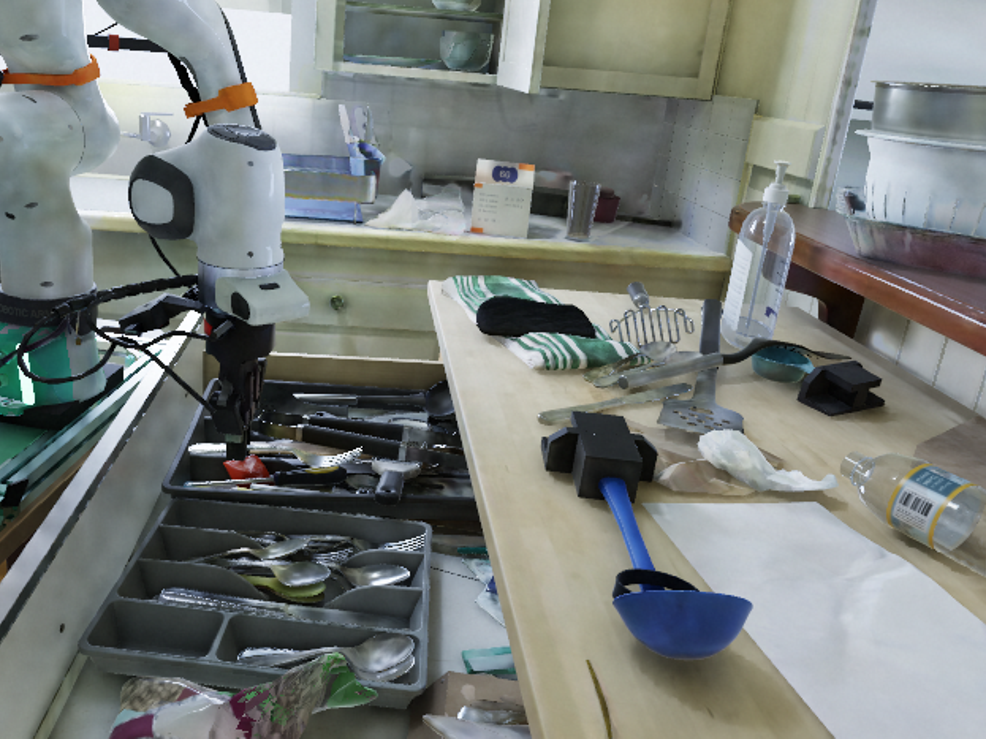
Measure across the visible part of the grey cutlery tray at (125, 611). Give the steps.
True size ~ 30.9 cm
Opposite edges: (117, 580), (428, 617)
Size in pixels = sqrt((428 - 117)**2 + (617 - 580)**2) = 313 px
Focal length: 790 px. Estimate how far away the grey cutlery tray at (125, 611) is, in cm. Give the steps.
Depth = focal length * true size / size in pixels = 790 * 30.9 / 313 = 78.0 cm
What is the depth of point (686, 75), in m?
1.898
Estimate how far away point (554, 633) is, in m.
0.537
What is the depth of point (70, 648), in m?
0.701
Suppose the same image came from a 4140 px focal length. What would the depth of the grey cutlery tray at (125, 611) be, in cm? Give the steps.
Depth = focal length * true size / size in pixels = 4140 * 30.9 / 313 = 408.7 cm
